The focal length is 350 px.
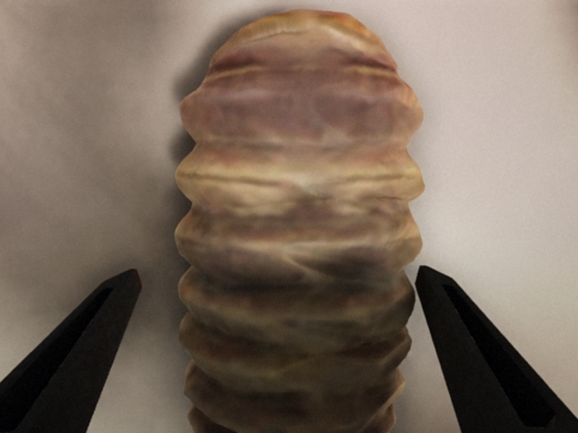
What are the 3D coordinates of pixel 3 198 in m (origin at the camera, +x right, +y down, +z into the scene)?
(-0.104, -0.006, 0.129)

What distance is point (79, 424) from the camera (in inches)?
3.23

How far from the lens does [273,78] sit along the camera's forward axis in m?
0.09

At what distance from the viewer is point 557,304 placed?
0.13 metres

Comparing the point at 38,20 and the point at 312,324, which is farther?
the point at 38,20

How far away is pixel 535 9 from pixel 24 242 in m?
0.20

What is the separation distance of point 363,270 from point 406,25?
8.5 centimetres

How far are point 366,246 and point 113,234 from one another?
9.4 cm

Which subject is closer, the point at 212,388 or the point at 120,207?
the point at 212,388

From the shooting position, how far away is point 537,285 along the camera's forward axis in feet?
0.44

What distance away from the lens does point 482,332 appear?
0.09 m

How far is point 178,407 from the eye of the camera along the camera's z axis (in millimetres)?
142

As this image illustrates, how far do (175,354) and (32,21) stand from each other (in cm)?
12.8

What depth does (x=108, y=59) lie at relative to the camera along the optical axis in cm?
12.1

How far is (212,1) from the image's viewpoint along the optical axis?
118mm

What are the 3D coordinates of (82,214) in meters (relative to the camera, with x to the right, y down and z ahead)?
(-0.075, -0.001, 0.129)

